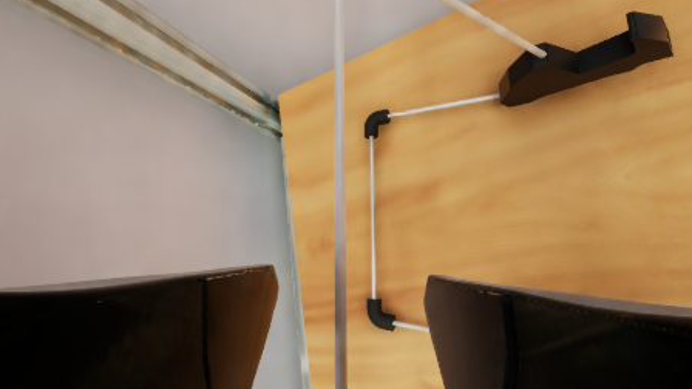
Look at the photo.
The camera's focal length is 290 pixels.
**Question:** Relative to where the hand is now, is the wire stand near column 519, row 77 left or right?
**Answer:** right

**Question:** Determine whether the spot at column 413, row 223 or the spot at column 162, row 76 is closer to the gripper's fingertip.
**Answer:** the spot at column 413, row 223

**Question:** How far the fingers are from the spot at column 147, row 216? (in centimeters)
**Answer:** approx. 17.3 centimeters

